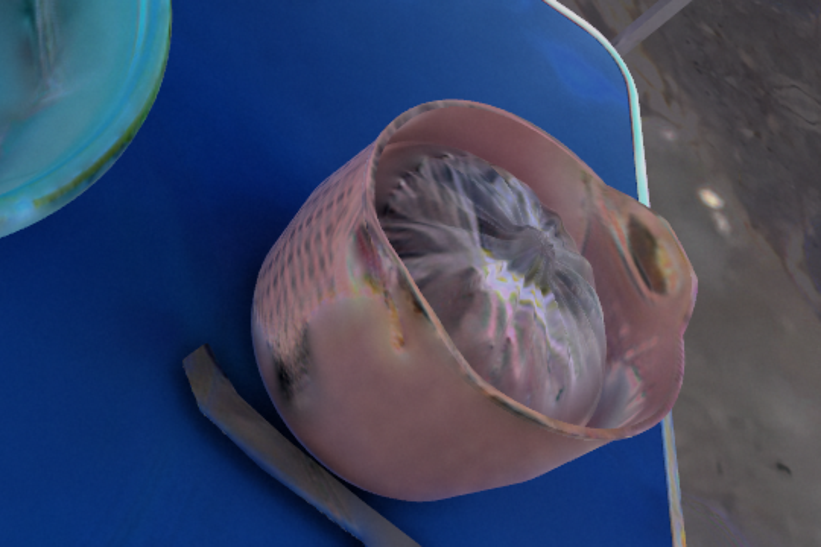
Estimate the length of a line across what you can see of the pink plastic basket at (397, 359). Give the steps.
Physical size ~ 16.6 cm
Edge pixels: (304, 203), (626, 438)
Size in pixels = sqrt((626 - 304)**2 + (438 - 203)**2) = 399 px
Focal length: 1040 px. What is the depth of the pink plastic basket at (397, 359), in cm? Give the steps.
Distance from the camera = focal length * physical size / size in pixels = 1040 * 16.6 / 399 = 43.3 cm
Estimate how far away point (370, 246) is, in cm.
40.4
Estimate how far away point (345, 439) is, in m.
0.447
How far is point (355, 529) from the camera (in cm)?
46.3
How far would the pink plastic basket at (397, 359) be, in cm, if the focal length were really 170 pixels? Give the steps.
Distance from the camera = focal length * physical size / size in pixels = 170 * 16.6 / 399 = 7.1 cm
